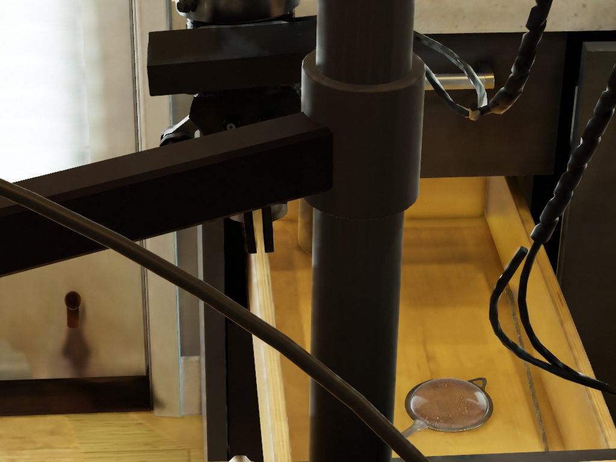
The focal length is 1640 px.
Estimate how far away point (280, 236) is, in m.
1.68
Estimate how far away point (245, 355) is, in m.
1.64
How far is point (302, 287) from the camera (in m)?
1.60
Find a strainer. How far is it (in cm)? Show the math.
Pixel: (464, 399)
Edge pixels: (405, 409), (492, 401)
Span in the image = sqrt((492 - 405)^2 + (409 - 401)^2) = 87 px
Physical span: about 7.7 cm
Distance from the camera = focal length * physical span / span in the image = 1640 * 7.7 / 87 = 145.1 cm
